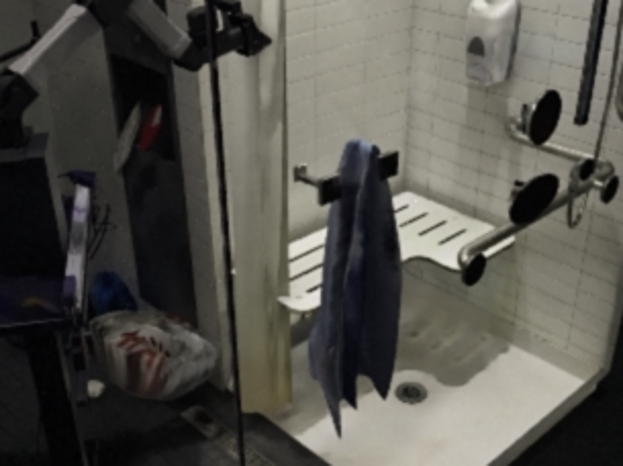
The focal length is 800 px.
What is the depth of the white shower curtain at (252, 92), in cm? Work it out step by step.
Actual size ≈ 15.4 cm
Endpoints: (229, 93), (285, 91)
Apparent size = √((285 - 229)² + (93 - 91)²) = 56 px
Depth = focal length × actual size / apparent size = 800 × 15.4 / 56 = 220.0 cm
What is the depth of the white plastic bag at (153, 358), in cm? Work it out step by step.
Actual size ≈ 29.7 cm
Endpoints: (153, 311), (153, 398)
Apparent size = 398 - 311 = 87 px
Depth = focal length × actual size / apparent size = 800 × 29.7 / 87 = 273.1 cm
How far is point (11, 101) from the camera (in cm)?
159.7
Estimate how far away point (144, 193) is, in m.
2.728
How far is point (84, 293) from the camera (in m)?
1.661
